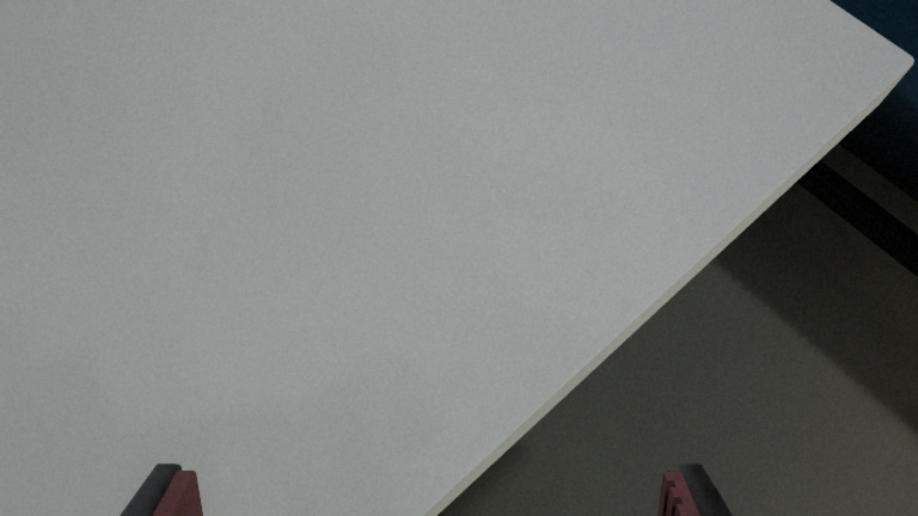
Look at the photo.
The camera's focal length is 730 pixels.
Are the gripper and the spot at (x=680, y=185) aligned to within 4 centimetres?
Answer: No
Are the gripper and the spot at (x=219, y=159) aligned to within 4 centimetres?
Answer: No
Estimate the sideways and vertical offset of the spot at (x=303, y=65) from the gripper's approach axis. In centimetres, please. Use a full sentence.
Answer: To line the gripper up with the spot at (x=303, y=65) in its own frame, it should move 5.0 centimetres left and 5.7 centimetres up.
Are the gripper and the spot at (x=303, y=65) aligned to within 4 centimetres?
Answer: No
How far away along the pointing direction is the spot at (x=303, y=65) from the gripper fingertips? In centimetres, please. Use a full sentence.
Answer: The along-axis distance from the fingertips to the spot at (x=303, y=65) works out to 14.9 centimetres.
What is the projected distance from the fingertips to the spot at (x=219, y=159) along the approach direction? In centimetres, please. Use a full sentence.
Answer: The gripper's remaining advance to be level with the spot at (x=219, y=159) is 11.9 centimetres.
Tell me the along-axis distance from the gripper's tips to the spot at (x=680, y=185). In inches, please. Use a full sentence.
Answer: The along-axis distance from the fingertips to the spot at (x=680, y=185) works out to 4.4 inches.
